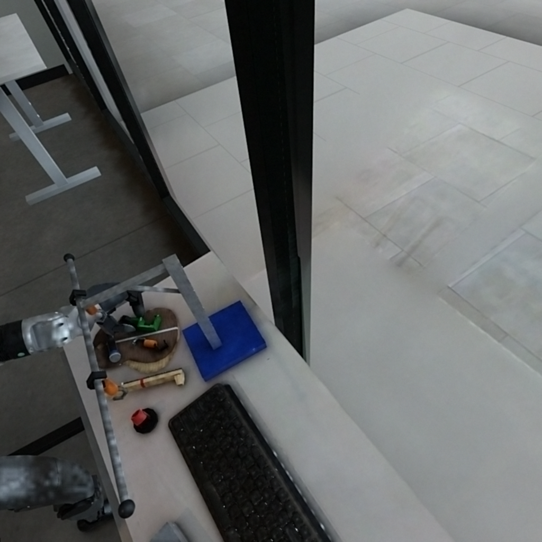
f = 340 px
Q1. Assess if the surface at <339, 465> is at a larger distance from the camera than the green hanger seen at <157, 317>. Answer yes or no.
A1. no

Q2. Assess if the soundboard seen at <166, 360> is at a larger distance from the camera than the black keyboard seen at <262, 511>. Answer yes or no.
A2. yes

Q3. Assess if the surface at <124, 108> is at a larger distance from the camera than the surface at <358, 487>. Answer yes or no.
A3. yes

